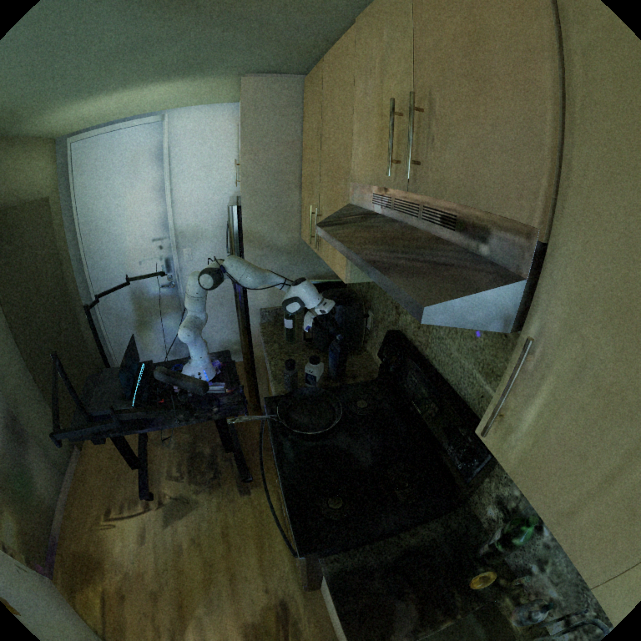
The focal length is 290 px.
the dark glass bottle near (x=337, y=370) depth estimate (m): 1.5
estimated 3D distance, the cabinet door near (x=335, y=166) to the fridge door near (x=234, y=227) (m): 0.9
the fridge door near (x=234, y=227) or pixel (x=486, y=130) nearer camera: pixel (x=486, y=130)
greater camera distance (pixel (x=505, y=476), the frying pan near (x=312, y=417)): frying pan near (x=312, y=417)
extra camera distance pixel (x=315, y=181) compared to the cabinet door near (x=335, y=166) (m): 0.3
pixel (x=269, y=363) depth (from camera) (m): 1.6
